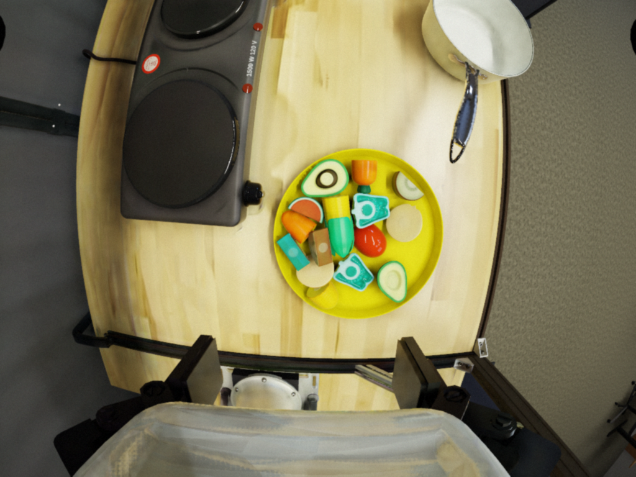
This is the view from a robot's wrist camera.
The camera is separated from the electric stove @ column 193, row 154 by 13 inches.
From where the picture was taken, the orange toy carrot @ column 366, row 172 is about 14 inches away.
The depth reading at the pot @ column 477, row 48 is 14 inches.
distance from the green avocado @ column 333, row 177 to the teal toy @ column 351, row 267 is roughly 5 inches
